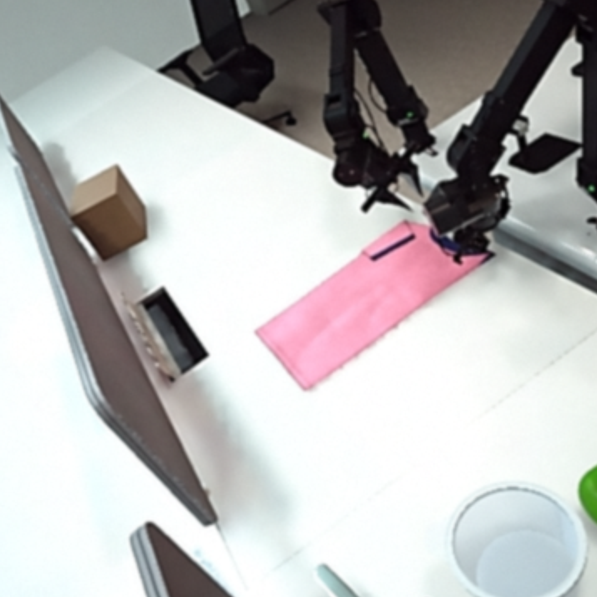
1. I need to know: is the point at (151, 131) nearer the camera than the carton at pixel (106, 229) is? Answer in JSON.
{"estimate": false}
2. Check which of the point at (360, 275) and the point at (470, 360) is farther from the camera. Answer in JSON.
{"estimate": "point at (360, 275)"}
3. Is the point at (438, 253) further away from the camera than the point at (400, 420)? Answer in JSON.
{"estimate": true}
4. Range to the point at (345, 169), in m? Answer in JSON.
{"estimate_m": 1.19}
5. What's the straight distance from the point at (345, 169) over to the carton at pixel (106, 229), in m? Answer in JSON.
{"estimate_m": 0.88}
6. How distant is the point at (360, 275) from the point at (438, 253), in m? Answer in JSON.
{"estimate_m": 0.16}
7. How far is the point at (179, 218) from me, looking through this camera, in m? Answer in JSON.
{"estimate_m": 1.86}
